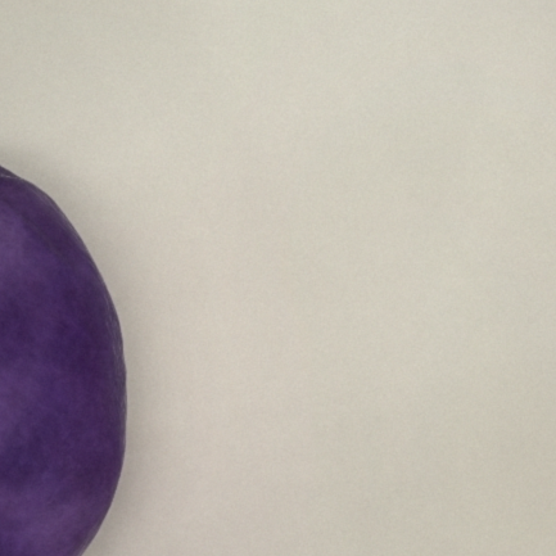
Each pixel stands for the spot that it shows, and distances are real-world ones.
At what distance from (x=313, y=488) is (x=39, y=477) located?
0.248 feet

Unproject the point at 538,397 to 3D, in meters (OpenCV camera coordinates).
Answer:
(0.052, 0.024, 0.606)

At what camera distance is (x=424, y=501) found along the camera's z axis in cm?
59.7

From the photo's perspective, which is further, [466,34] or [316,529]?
[466,34]

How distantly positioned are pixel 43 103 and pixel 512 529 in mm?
129

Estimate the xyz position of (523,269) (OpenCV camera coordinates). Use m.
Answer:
(0.050, -0.002, 0.615)

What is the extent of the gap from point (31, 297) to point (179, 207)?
2.94 inches

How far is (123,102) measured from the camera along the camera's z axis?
2.040ft

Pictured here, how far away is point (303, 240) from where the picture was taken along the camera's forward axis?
2.014 feet

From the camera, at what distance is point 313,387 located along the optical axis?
1.980 ft

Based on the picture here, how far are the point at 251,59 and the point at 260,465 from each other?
8.7cm

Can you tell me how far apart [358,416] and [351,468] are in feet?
0.035

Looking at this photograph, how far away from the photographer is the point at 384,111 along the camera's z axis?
62.5 centimetres

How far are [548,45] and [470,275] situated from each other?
0.178ft

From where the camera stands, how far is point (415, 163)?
2.039ft

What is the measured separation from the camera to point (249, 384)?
0.603 meters

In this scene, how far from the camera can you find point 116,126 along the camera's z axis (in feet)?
2.034

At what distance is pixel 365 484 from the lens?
1.959ft

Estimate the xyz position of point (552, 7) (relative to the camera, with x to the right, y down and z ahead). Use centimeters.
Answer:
(5.8, -5.7, 63.6)
